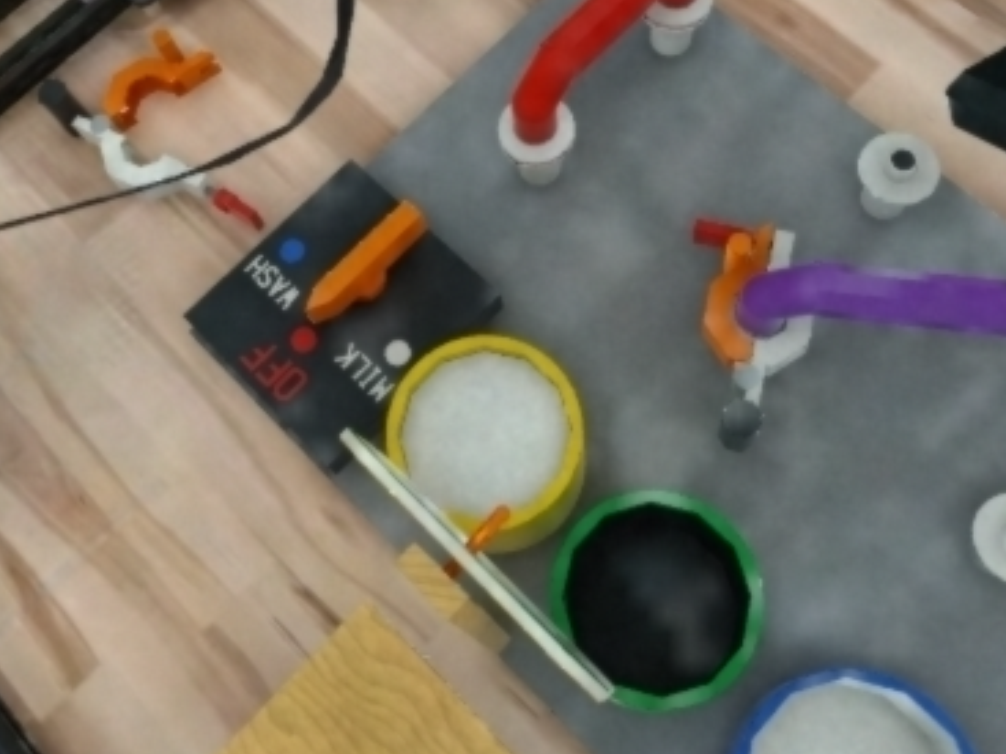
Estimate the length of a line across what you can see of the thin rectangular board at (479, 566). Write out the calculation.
Actual size ≈ 12.8 cm
Edge pixels: (343, 430), (608, 695)
Apparent size = sqrt((608 - 343)^2 + (695 - 430)^2) = 375 px
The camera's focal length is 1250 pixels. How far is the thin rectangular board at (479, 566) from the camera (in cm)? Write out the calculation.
Distance = focal length * actual size / apparent size = 1250 * 12.8 / 375 = 42.7 cm
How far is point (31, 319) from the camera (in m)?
0.708
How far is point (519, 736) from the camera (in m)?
0.599
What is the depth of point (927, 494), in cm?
60.9
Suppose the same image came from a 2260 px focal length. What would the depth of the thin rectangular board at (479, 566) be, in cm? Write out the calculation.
Distance = focal length * actual size / apparent size = 2260 * 12.8 / 375 = 77.1 cm
